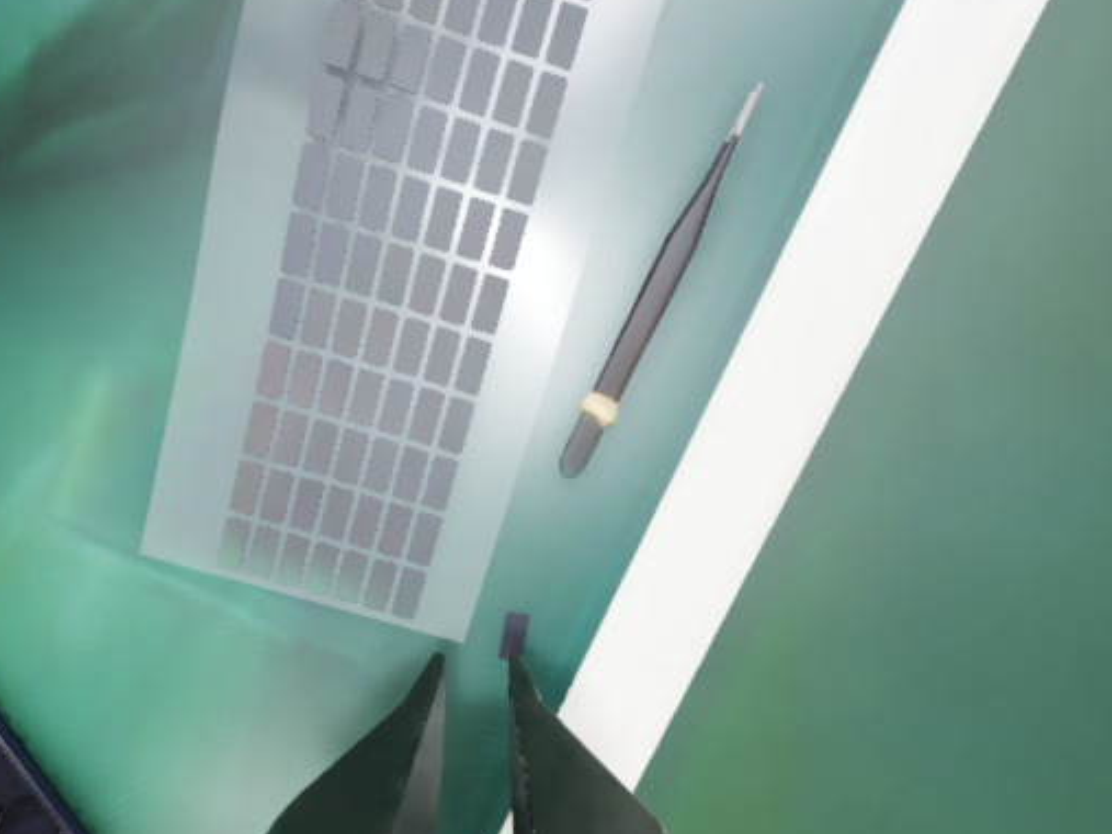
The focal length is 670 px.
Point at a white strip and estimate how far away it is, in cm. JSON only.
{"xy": [825, 325], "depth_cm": 21.9}
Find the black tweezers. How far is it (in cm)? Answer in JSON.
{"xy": [654, 290], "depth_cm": 21.0}
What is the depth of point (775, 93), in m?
0.207
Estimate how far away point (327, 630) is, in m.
0.240
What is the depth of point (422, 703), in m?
0.148
